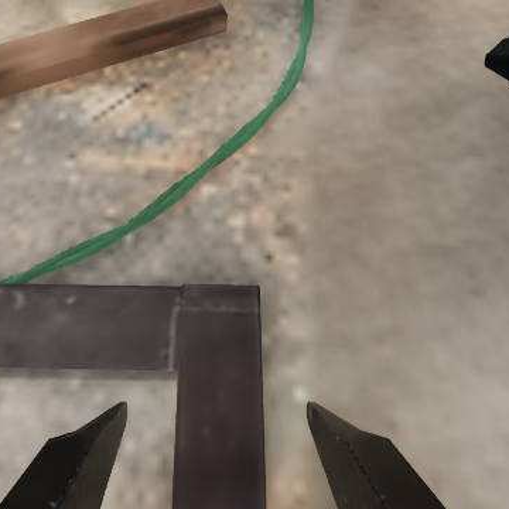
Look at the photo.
Question: Check whether the green cord at (88, 248) sits less than 2 inches away from the jaw tips. Answer yes or no.
Answer: no

Question: Check whether the point at (68, 256) sits less than 8 inches away from the jaw tips. Answer yes or no.
Answer: yes

Question: Check whether the dark grey try square at (225, 372) sits less than 0.33 inches away from the jaw tips. Answer yes or no.
Answer: no

